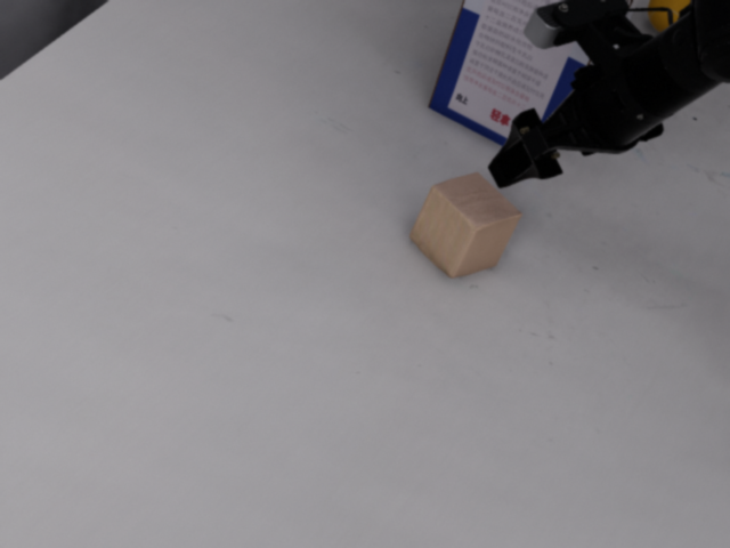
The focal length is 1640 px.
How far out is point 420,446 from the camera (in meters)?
1.204

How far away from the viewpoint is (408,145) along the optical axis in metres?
1.514

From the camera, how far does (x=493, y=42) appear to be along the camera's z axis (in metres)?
1.519

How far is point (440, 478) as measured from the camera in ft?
3.890

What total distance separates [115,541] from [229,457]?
120 millimetres

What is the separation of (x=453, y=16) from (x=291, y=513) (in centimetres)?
77.7

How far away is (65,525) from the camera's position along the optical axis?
103.5 centimetres

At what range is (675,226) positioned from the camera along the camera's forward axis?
61.64 inches

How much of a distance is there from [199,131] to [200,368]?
0.976 ft

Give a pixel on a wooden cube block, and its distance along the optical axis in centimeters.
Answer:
[448,220], 135.9 centimeters

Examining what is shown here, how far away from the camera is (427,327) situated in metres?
1.316

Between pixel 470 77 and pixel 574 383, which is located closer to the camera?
pixel 574 383

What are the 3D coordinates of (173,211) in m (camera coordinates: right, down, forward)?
(-0.154, -0.050, 1.318)

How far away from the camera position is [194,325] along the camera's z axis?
1.221m

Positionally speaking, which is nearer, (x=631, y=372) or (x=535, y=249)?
(x=631, y=372)

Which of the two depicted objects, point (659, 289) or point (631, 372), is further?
point (659, 289)

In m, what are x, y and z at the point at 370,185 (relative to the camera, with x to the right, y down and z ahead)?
(0.005, -0.078, 1.442)

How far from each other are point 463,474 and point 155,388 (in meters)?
0.233
